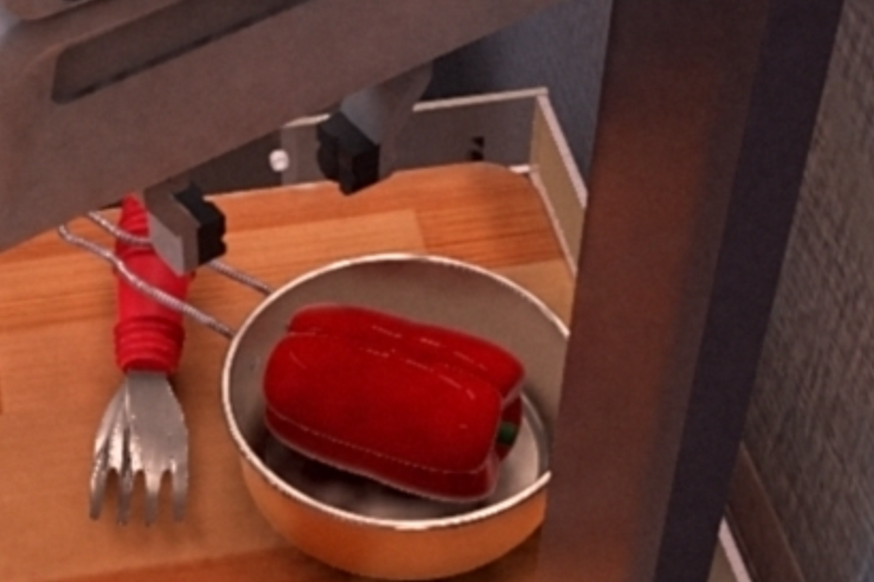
gripper aperture needed for the red bell pepper?
1.7 in.

For this image, determine the depth of the red bell pepper.
21.3 in.

longest dimension the red bell pepper
2.8 in.

Estimate the distance from the camera to the red handled fork seen at (139, 337).
23.0 in.

